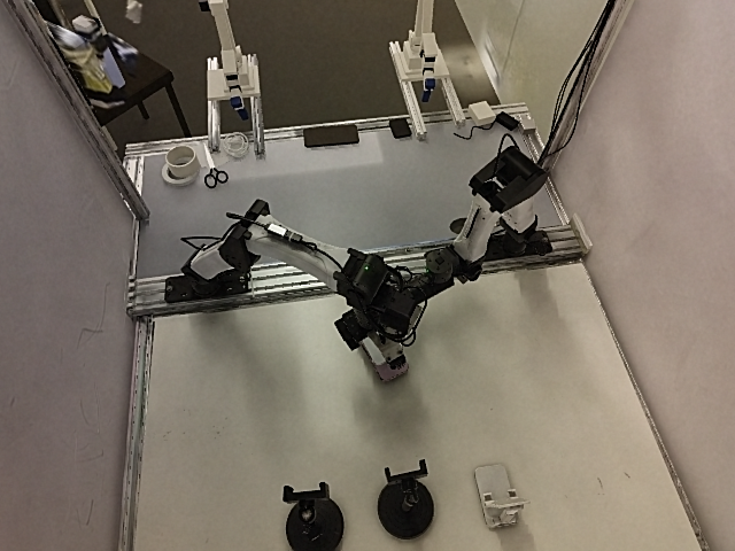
Prompt: When you look at this photo, can you tell me which of the two, the phone stand seen at (488, 483) or the flat dark block seen at (341, 138), is positioned farther away from the camera that took it?
Response: flat dark block

Prompt: When you look at this photo, can you tell me which of the two, the spot at pixel (237, 394) or the spot at pixel (520, 504), is positioned farther away from the camera that took it?
Response: spot at pixel (237, 394)

Prompt: When you look at this photo, can you tell me which of the two, the spot at pixel (279, 184) or the spot at pixel (307, 377), is positioned farther away from the camera that took it?
Response: spot at pixel (279, 184)

Prompt: Estimate how far from the lens the spot at pixel (190, 455) is. Answer in inches.
Response: 41.7

Prompt: How much distance separates the camera from the spot at pixel (348, 451)? Answer in inches.
Response: 42.0

